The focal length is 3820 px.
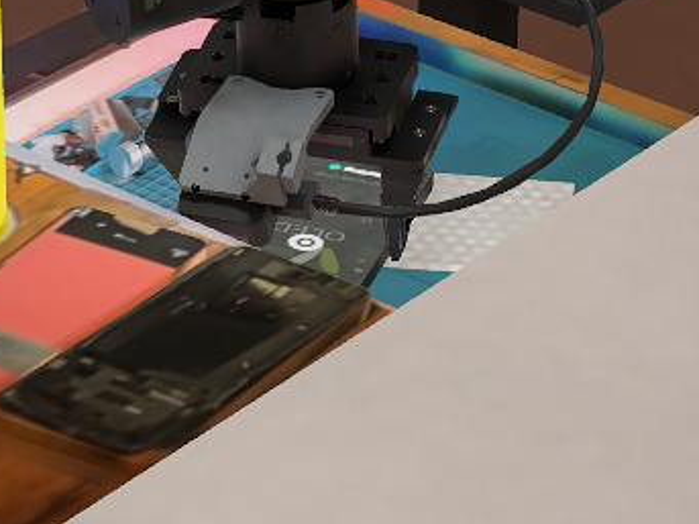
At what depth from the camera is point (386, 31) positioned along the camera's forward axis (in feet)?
6.853

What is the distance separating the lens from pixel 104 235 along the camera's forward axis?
5.614 ft

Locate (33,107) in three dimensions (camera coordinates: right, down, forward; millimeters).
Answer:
(-169, -83, 2039)

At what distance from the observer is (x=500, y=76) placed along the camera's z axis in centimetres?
204.9

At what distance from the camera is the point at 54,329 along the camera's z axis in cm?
164.2

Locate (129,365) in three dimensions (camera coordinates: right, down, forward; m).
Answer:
(-0.093, 0.044, 1.612)

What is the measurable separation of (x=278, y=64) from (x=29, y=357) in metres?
0.222

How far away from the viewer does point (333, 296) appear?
65.48 inches

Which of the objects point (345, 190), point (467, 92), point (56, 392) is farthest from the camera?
point (467, 92)

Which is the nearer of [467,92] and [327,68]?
[327,68]

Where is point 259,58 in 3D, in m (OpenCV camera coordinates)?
(-0.042, -0.094, 1.770)

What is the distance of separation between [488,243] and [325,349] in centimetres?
28.2

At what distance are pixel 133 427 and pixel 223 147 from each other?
0.216 meters

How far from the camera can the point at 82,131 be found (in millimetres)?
2007

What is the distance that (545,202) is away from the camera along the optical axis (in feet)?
6.376

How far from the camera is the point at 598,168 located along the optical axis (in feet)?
6.507

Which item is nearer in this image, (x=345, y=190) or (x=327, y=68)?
(x=327, y=68)

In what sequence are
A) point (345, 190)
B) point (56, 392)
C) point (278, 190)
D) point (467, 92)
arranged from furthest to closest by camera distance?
point (467, 92), point (345, 190), point (278, 190), point (56, 392)

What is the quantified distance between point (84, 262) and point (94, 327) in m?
0.054

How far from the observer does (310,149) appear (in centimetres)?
178.5

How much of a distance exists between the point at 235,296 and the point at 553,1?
0.514 metres

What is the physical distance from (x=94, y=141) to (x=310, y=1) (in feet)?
0.918

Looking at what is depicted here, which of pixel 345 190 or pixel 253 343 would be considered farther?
pixel 345 190
